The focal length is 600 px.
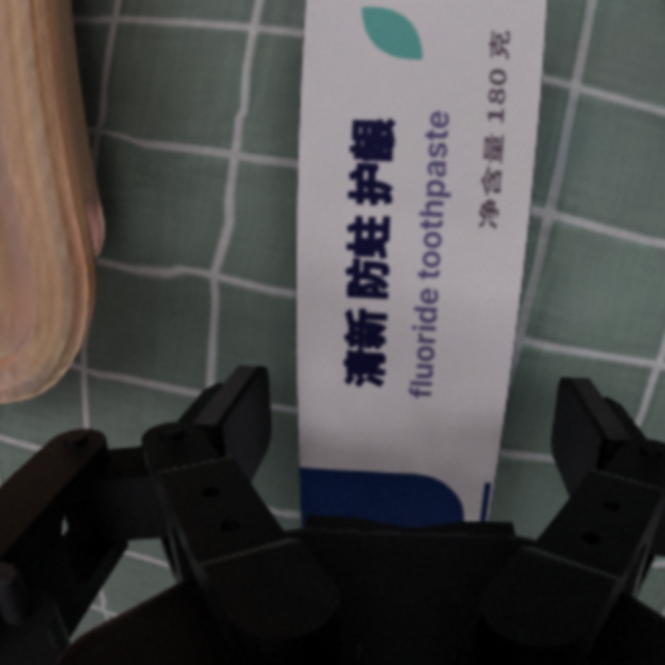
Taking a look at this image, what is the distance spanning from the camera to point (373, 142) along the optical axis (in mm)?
124

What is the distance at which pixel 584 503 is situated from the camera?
0.247 ft

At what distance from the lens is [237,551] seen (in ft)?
0.224

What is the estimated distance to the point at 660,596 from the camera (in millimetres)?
197

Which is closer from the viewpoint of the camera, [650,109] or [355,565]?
[355,565]

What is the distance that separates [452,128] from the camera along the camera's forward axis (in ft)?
0.396

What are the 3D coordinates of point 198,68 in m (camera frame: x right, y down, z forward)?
(-0.042, -0.078, 0.165)

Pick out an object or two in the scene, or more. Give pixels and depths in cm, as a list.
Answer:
- beige lidded food container (94, 216): 17.0 cm

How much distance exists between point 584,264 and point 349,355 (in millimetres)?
79

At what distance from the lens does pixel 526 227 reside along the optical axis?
0.124 meters

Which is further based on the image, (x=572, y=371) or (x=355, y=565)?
(x=572, y=371)

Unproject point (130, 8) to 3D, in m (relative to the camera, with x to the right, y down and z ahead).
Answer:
(-0.065, -0.100, 0.162)

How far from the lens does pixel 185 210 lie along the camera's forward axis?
0.583 ft

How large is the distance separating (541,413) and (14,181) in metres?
0.162

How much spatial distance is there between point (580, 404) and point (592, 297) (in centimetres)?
5.8

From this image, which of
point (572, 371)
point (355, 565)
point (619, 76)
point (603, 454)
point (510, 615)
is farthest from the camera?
point (572, 371)

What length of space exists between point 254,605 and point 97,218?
5.79 inches

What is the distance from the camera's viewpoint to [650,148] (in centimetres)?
15.1
